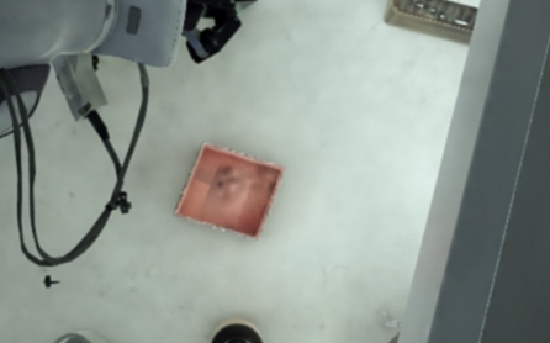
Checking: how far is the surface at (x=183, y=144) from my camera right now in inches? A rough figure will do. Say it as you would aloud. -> Thirty-five inches.
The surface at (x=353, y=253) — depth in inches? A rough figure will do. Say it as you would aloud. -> Thirty-five inches.
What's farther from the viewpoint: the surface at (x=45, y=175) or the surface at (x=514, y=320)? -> The surface at (x=45, y=175).
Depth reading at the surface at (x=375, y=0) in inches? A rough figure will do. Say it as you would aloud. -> Thirty-six inches.
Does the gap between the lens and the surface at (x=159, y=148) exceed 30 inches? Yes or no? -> Yes.
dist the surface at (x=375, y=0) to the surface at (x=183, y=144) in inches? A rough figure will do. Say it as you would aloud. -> Nine inches.
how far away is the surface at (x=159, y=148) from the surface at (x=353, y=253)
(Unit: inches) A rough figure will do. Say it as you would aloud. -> Eight inches.
